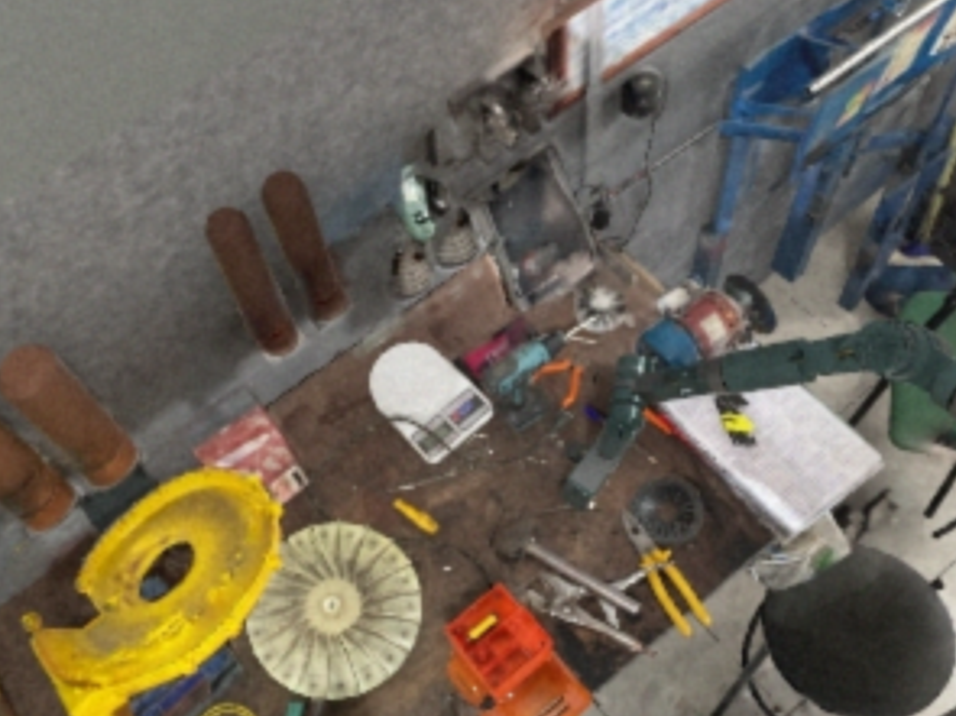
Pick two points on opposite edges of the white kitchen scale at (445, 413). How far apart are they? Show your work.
Physical span ≈ 20.6 cm
Edge pixels: (382, 354), (466, 438)
Span in pixels = √((466 - 382)² + (438 - 354)²) = 119 px
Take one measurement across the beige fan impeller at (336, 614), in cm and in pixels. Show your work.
Physical span ≈ 26.4 cm
Edge pixels: (303, 692), (373, 531)
Span in pixels = √((373 - 303)² + (692 - 531)²) = 176 px
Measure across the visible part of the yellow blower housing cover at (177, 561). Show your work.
Physical span ≈ 40.5 cm
Edge pixels: (66, 712), (244, 473)
Span in pixels = √((244 - 66)² + (712 - 473)²) = 298 px
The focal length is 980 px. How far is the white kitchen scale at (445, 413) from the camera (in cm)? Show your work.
Distance = focal length · physical span / span in pixels = 980 · 20.6 / 119 = 169.6 cm
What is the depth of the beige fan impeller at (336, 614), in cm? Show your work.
Distance = focal length · physical span / span in pixels = 980 · 26.4 / 176 = 147.0 cm
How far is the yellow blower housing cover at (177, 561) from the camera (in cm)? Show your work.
Distance = focal length · physical span / span in pixels = 980 · 40.5 / 298 = 133.2 cm
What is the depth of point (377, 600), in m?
1.486
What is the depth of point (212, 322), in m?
1.459
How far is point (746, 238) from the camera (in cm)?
253.5
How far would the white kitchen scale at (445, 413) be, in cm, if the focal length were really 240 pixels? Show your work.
Distance = focal length · physical span / span in pixels = 240 · 20.6 / 119 = 41.5 cm
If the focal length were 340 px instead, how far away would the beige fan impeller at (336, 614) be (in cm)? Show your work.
Distance = focal length · physical span / span in pixels = 340 · 26.4 / 176 = 51.0 cm
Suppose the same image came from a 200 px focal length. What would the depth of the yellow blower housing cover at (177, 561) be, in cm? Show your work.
Distance = focal length · physical span / span in pixels = 200 · 40.5 / 298 = 27.2 cm
